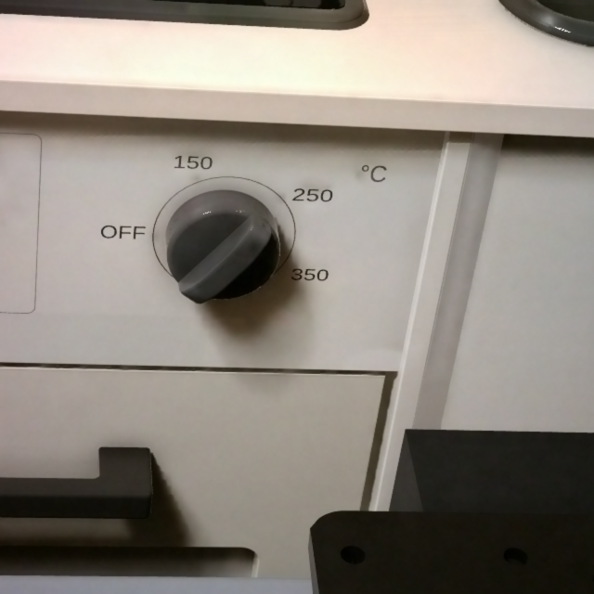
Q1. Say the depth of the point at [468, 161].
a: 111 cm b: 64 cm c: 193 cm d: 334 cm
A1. b

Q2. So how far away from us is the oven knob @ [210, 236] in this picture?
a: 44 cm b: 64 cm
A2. b

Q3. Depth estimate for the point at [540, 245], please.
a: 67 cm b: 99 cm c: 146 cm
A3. a

